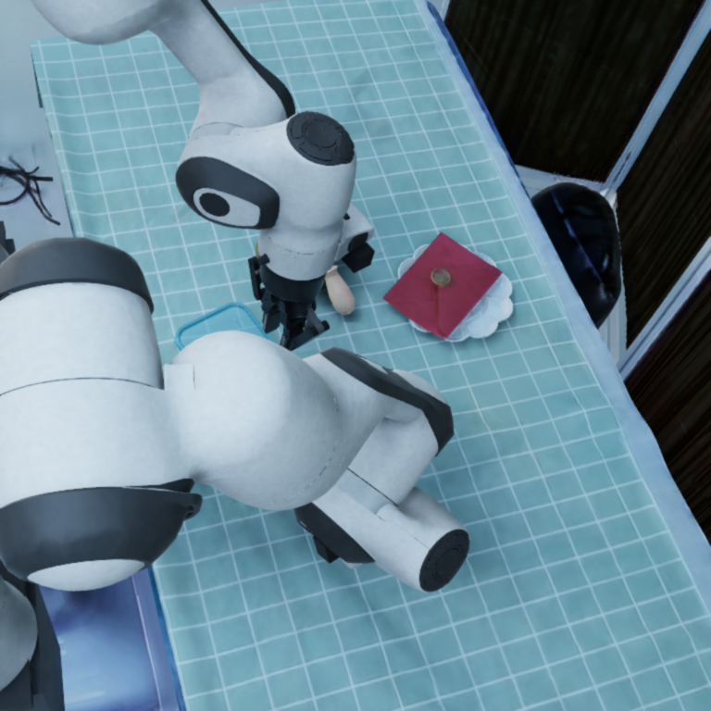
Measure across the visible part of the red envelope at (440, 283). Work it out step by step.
Actual span: about 11.2 cm
Edge pixels: (414, 261), (471, 309)
Span in pixels = sqrt((471 - 414)^2 + (309 - 261)^2) = 75 px
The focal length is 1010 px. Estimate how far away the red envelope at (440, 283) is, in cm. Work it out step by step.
Distance = focal length * actual span / span in pixels = 1010 * 11.2 / 75 = 150.8 cm
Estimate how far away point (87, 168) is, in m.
1.520
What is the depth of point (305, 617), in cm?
121.4
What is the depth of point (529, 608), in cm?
127.0
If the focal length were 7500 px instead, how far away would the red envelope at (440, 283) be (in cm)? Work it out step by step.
Distance = focal length * actual span / span in pixels = 7500 * 11.2 / 75 = 1120.0 cm
